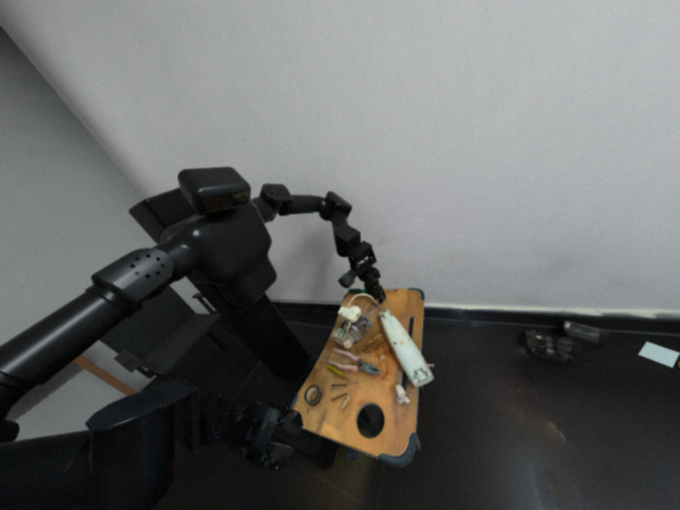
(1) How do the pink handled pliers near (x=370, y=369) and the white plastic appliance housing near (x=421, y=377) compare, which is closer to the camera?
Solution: The white plastic appliance housing
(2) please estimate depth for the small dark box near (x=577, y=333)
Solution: 92.8 cm
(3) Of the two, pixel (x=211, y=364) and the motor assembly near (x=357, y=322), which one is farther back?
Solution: Pixel (x=211, y=364)
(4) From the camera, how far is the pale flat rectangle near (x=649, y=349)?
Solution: 83.7 cm
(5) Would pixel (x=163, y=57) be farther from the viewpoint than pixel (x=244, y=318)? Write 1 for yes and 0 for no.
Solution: 1
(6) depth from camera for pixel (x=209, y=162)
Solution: 136.3 cm
